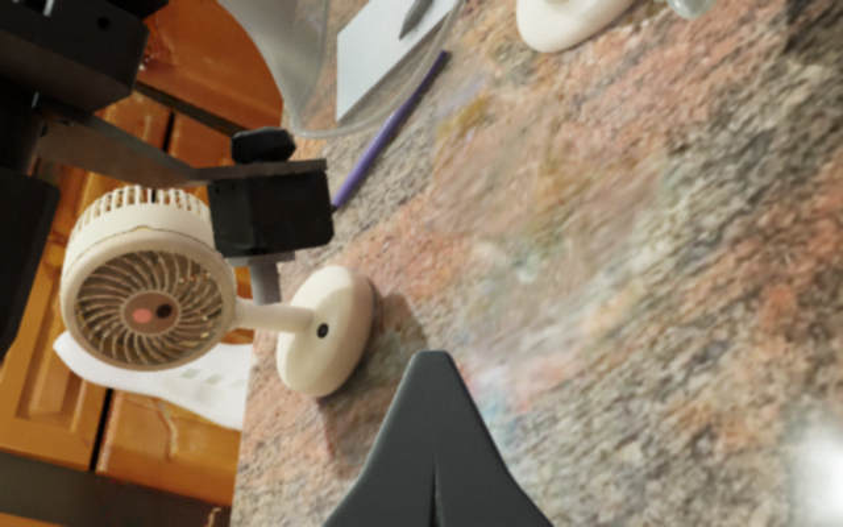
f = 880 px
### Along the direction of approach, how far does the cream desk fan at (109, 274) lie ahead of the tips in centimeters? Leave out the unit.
23.7

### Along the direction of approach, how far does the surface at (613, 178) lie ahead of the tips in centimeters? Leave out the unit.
24.1

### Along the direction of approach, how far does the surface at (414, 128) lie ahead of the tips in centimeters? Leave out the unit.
39.6

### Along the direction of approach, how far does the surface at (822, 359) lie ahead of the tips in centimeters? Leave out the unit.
11.4

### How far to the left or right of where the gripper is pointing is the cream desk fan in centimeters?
14.8 to the left

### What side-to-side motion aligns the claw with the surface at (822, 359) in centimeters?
12.5 to the right

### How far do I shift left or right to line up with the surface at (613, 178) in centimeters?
8.3 to the right

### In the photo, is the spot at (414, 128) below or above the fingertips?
above

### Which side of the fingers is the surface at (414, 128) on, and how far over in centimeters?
0.6 to the left

